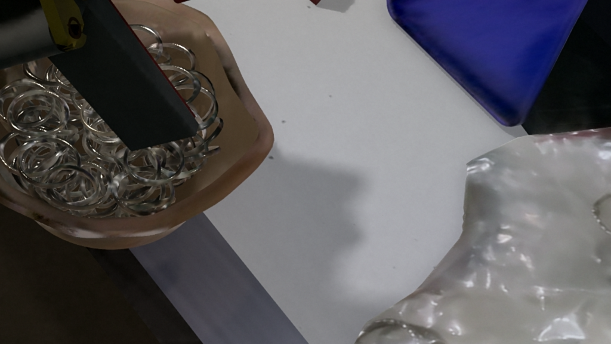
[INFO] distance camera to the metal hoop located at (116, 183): 62 centimeters
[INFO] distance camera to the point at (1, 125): 64 centimeters
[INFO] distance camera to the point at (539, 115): 69 centimeters
